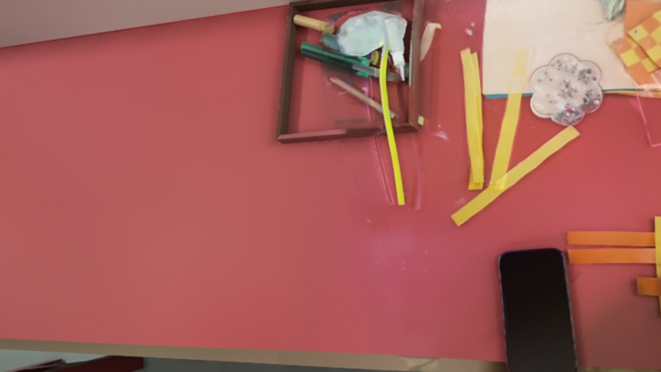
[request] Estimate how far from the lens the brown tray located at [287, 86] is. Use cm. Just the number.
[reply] 88.6
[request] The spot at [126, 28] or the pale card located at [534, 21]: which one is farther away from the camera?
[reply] spot at [126, 28]
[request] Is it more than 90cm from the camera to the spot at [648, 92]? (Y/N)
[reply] N.
